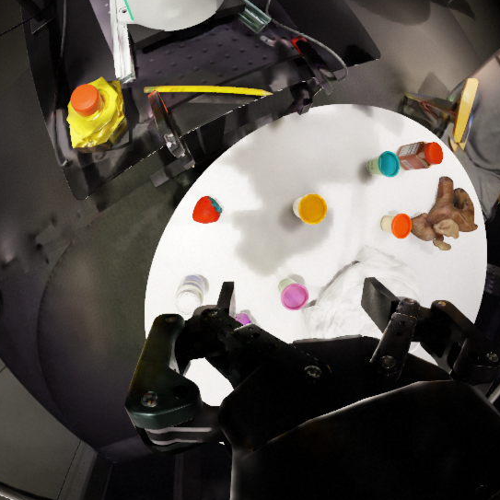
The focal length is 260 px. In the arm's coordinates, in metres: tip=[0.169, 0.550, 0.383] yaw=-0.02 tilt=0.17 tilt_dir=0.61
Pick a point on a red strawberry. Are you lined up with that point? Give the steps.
Red strawberry: pixel (207, 205)
Going straight down, the gripper lands at: (247, 231)
Offset right in the picture ≈ -0.068 m
Offset up in the picture ≈ 0.047 m
Picture right, in the arm's axes = (cos(yaw), sin(yaw)) = (cos(-0.02), sin(-0.02)) = (1.000, -0.020)
Picture up, in the arm's axes = (-sin(yaw), cos(yaw)) = (0.020, 1.000)
Move = offset right × picture right + offset up × picture up = -0.068 × (1.000, -0.020) + 0.047 × (0.020, 1.000) = (-0.067, 0.048) m
Target = tip + move = (0.169, 0.550) + (-0.067, 0.048) = (0.102, 0.598) m
Distance to move = √((-0.067)² + 0.048²) = 0.082 m
Lined up (within 0.02 m)? 0.082 ≥ 0.02, so no
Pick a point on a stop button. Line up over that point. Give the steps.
Stop button: pixel (93, 119)
Going straight down, the gripper lands at: (247, 231)
Offset right in the picture ≈ -0.206 m
Offset up in the picture ≈ 0.163 m
Picture right, in the arm's axes = (cos(yaw), sin(yaw)) = (cos(-0.02), sin(-0.02)) = (1.000, -0.020)
Picture up, in the arm's axes = (-sin(yaw), cos(yaw)) = (0.020, 1.000)
Move = offset right × picture right + offset up × picture up = -0.206 × (1.000, -0.020) + 0.163 × (0.020, 1.000) = (-0.203, 0.167) m
Target = tip + move = (0.169, 0.550) + (-0.203, 0.167) = (-0.034, 0.717) m
Distance to move = √((-0.203)² + 0.167²) = 0.263 m
Lined up already (within 0.02 m)? 0.263 ≥ 0.02, so no
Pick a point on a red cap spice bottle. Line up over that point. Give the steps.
Red cap spice bottle: pixel (405, 154)
Going straight down, the gripper lands at: (247, 231)
Offset right in the picture ≈ 0.320 m
Offset up in the picture ≈ 0.157 m
Picture right, in the arm's axes = (cos(yaw), sin(yaw)) = (cos(-0.02), sin(-0.02)) = (1.000, -0.020)
Picture up, in the arm's axes = (-sin(yaw), cos(yaw)) = (0.020, 1.000)
Move = offset right × picture right + offset up × picture up = 0.320 × (1.000, -0.020) + 0.157 × (0.020, 1.000) = (0.323, 0.151) m
Target = tip + move = (0.169, 0.550) + (0.323, 0.151) = (0.492, 0.701) m
Distance to move = √(0.323² + 0.151²) = 0.357 m
Lined up already (within 0.02 m)? 0.357 ≥ 0.02, so no
